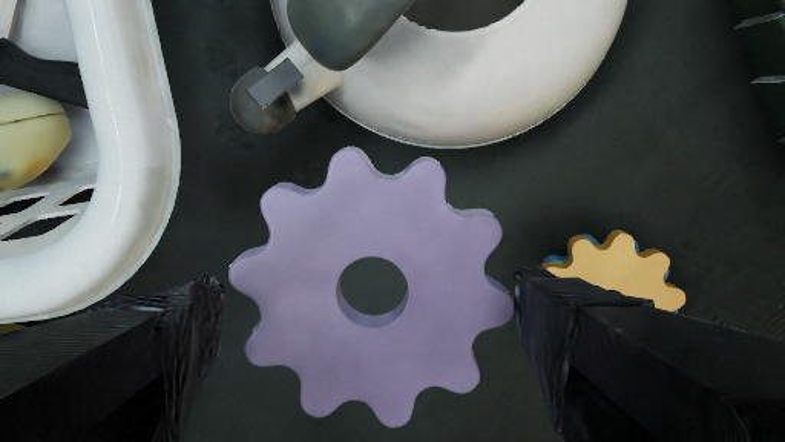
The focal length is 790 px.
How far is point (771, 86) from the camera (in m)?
0.27
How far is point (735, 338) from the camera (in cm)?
9.8
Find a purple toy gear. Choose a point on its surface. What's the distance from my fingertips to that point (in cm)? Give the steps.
Where the fingertips would meet: pixel (372, 286), depth ≈ 15.0 cm
Purple toy gear: pixel (431, 237), depth ≈ 14.4 cm
Forward = object depth − fingertip depth = 14.4 − 15.0 = -0.6 cm
Right of the fingertips ≈ 1.1 cm
Down from the fingertips ≈ -1.0 cm
Straight-line distance = √(forward² + right² + down²) = √((-0.6)² + 1.1² + (-1.0)²) = 1.6 cm
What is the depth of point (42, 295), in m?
0.19
